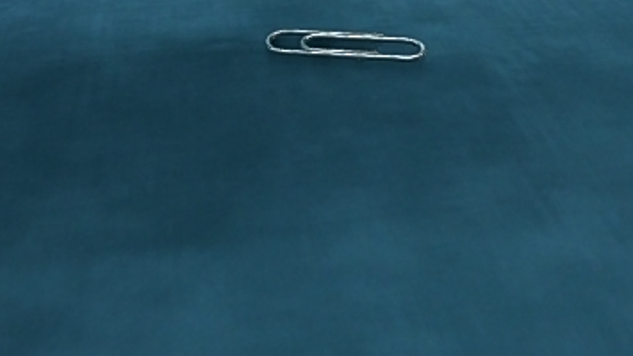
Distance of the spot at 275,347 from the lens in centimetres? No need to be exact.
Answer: Roughly 7 cm
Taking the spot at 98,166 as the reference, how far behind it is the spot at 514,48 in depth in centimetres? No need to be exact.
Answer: Roughly 2 cm
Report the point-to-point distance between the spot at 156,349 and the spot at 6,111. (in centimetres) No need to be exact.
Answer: Roughly 5 cm
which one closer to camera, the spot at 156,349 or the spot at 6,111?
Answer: The spot at 156,349
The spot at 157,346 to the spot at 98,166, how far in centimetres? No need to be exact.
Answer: Roughly 3 cm
